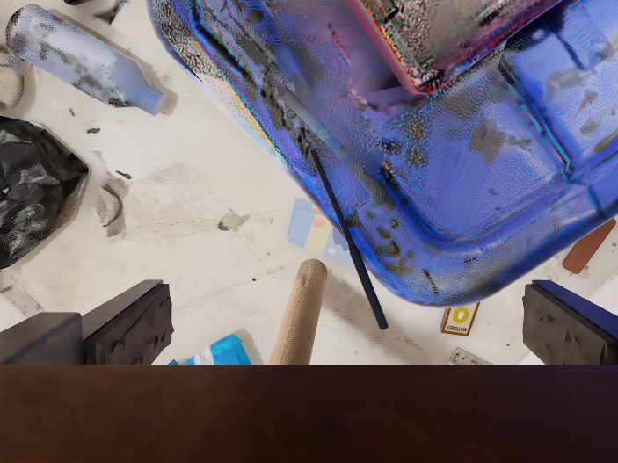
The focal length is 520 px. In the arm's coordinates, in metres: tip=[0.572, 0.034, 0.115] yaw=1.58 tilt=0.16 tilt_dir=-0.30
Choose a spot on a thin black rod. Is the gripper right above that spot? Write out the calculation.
Thin black rod: at (374, 302)
Where the gripper would land: (355, 186)
Error right in the image ≈ 0.010 m
Error up in the image ≈ -0.061 m
Image right, in the arm's axes = (cos(yaw), sin(yaw)) = (cos(1.58), sin(1.58)) = (-0.009, 1.000)
Image up, in the arm's axes = (-sin(yaw), cos(yaw)) = (-1.000, -0.009)
Move = error right × image right + error up × image up = 0.010 × (-0.009, 1.000) + (-0.061) × (-1.000, -0.009) = (0.061, 0.011) m
New position = tip + move = (0.572, 0.034) + (0.061, 0.011) = (0.633, 0.045) m
Distance to move = √(0.061² + 0.011²) = 0.062 m
Lined up (within 0.02 m)? 0.062 ≥ 0.02, so no
